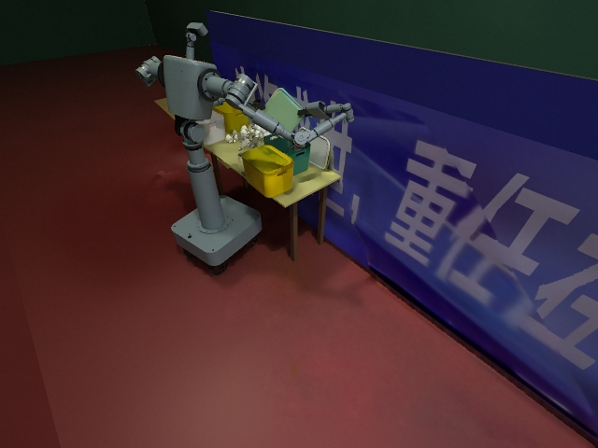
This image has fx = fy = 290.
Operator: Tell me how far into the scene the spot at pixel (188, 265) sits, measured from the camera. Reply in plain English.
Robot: 2.41 m, roughly.
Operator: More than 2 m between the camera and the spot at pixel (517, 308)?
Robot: No.
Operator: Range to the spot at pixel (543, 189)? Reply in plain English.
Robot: About 1.17 m.
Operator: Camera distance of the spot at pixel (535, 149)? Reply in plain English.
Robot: Approximately 1.13 m.
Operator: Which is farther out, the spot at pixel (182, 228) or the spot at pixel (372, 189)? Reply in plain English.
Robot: The spot at pixel (182, 228) is deeper.
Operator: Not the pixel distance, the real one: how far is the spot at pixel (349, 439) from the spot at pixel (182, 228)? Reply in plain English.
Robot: Around 1.74 m.
